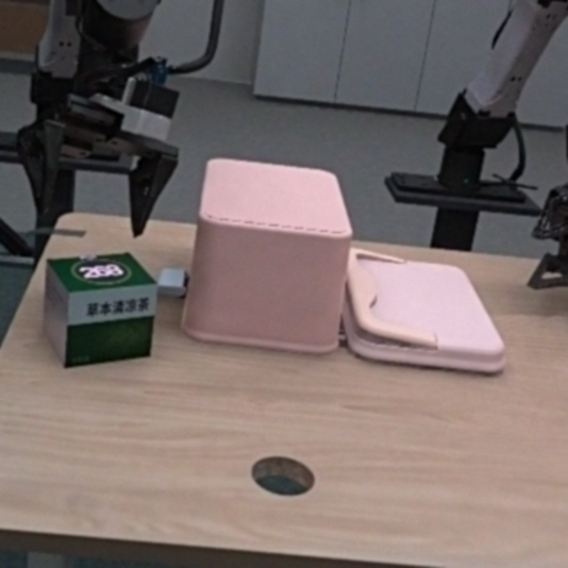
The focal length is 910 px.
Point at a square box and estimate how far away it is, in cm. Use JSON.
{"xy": [92, 315], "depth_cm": 79.9}
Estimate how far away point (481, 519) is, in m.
0.672
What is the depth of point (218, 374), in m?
0.827
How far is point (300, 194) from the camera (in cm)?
94.0
